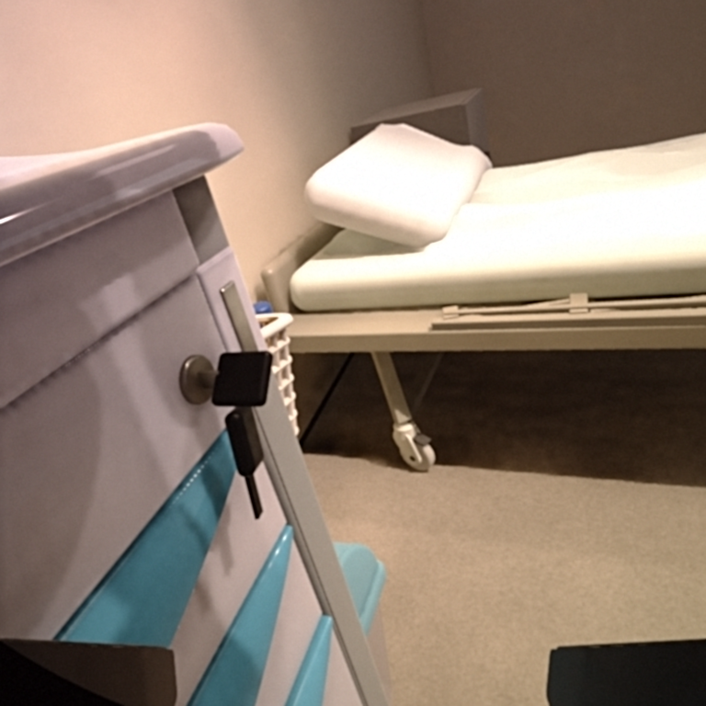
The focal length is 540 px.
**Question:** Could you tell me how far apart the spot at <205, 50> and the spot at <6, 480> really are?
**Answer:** 138 cm

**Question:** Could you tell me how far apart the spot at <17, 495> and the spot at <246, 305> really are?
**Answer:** 14 cm

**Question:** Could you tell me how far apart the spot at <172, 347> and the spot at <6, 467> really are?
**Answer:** 8 cm

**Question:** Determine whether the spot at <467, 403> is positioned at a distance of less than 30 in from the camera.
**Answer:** no

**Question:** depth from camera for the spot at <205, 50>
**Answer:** 129 cm

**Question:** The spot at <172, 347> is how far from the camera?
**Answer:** 22 cm

